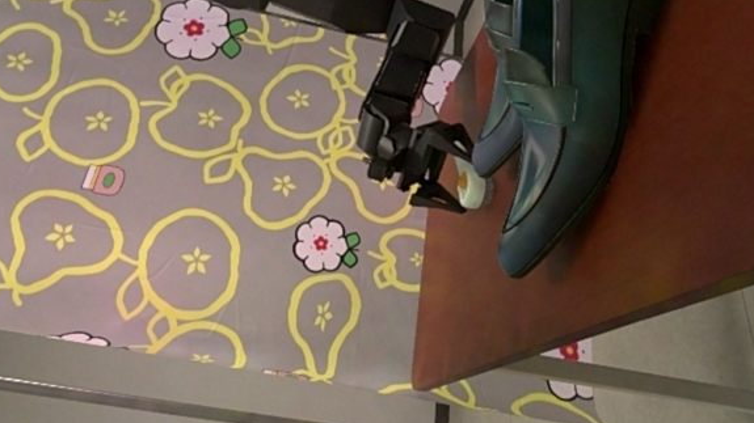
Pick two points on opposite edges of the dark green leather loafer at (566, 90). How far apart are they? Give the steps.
Physical size: about 10.1 cm
Edges: (505, 78), (631, 103)
Apparent size = sqrt((631 - 505)^2 + (103 - 78)^2) = 128 px
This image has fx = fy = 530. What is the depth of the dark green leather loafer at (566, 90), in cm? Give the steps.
Distance from the camera = focal length * physical size / apparent size = 530 * 10.1 / 128 = 41.8 cm
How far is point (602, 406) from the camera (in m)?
1.610
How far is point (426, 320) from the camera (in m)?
0.927
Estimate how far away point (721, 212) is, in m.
0.313
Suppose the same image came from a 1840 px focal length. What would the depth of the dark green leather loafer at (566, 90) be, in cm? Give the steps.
Distance from the camera = focal length * physical size / apparent size = 1840 * 10.1 / 128 = 145.2 cm
